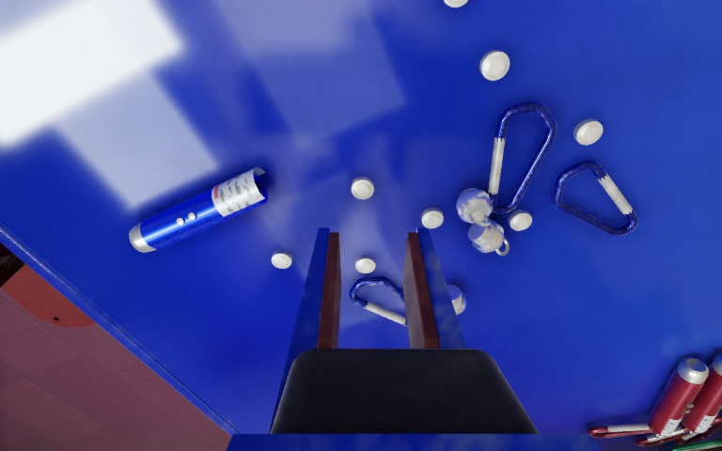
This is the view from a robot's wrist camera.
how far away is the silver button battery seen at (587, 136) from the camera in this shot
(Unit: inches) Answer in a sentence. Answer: The depth at the silver button battery seen at (587, 136) is 5.4 inches.
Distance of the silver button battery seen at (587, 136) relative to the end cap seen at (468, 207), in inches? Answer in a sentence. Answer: The straight-line distance between the end cap seen at (468, 207) and the silver button battery seen at (587, 136) is 1.9 inches.
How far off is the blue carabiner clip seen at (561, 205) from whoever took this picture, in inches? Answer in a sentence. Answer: The image puts the blue carabiner clip seen at (561, 205) at a depth of 6.1 inches.
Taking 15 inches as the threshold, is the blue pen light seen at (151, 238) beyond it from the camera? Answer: No.
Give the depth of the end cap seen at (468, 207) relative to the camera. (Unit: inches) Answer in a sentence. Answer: The estimated depth of the end cap seen at (468, 207) from the camera is 5.8 inches.
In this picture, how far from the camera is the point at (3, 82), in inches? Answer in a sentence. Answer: Along the camera's viewing axis, the point at (3, 82) is 5.2 inches out.
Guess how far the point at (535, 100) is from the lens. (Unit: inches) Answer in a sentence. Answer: The distance from the camera to the point at (535, 100) is 5.3 inches.
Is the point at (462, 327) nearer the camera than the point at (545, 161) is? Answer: No.
